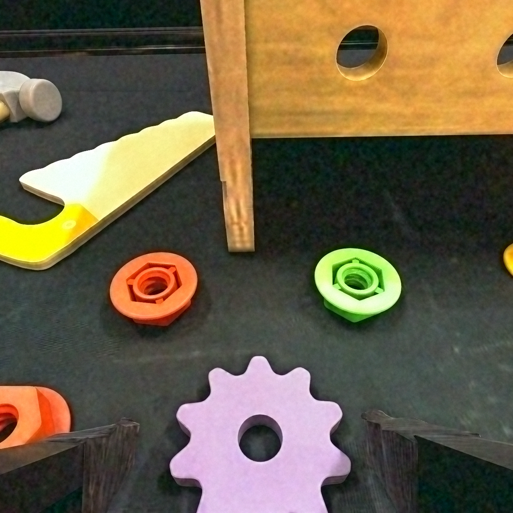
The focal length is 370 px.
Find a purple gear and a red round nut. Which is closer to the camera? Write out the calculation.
Purple gear: pixel (223, 492), depth ≈ 10.2 cm
Red round nut: pixel (175, 301), depth ≈ 14.2 cm
Comparison: 10.2 < 14.2
Closer: purple gear
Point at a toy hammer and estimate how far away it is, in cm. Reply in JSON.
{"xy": [34, 98], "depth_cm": 25.0}
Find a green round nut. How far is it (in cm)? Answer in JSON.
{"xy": [376, 293], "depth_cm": 14.7}
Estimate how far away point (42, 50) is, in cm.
36.1
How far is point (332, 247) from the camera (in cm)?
18.1
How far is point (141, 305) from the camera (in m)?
0.140
